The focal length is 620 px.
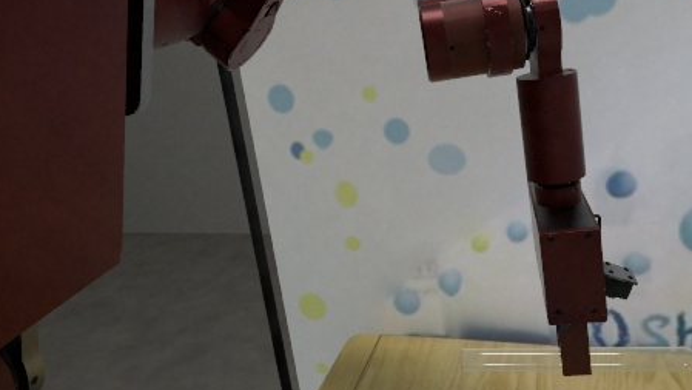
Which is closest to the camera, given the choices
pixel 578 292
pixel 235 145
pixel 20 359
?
pixel 578 292

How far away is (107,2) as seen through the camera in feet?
1.506

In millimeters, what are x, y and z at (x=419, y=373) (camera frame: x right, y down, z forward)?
(95, 226, 788)

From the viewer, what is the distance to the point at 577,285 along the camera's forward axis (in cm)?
44.2

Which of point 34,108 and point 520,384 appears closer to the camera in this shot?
point 34,108

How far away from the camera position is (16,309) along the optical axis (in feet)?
1.518

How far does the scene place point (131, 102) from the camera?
1.779 feet

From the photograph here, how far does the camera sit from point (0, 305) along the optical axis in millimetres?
447

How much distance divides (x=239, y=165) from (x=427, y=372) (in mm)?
393

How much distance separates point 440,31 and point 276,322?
2.202 feet

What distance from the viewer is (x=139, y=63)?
0.526 metres

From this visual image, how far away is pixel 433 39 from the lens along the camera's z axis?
0.440 m

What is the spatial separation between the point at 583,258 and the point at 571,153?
8.2cm

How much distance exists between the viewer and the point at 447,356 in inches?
31.95

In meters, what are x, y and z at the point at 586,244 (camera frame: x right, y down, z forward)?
(0.172, 0.035, 0.431)

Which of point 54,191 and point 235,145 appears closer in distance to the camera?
point 54,191
